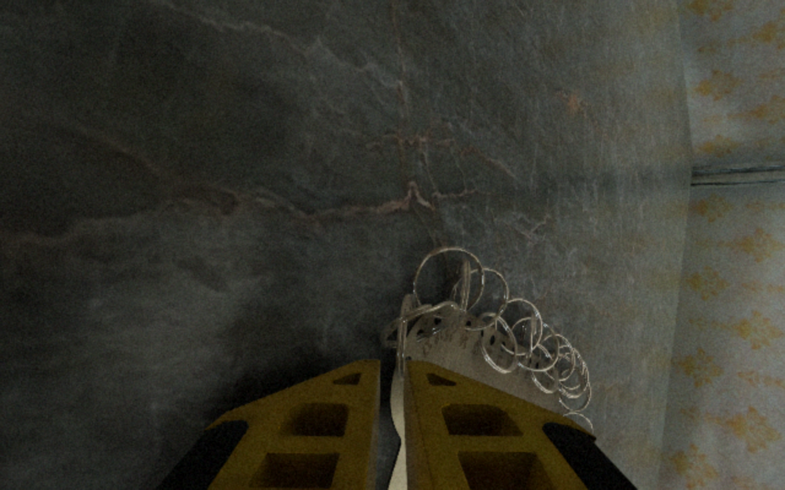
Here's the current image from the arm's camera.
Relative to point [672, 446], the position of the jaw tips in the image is higher.
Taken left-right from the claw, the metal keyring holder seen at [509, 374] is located 48 mm to the right.
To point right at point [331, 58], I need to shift 14 mm to the left and 67 mm up.
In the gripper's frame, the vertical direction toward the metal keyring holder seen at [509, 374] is down.
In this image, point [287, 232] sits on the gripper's left.
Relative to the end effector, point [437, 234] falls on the right.
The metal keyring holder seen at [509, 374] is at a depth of 161 mm.
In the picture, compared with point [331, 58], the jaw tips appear lower.
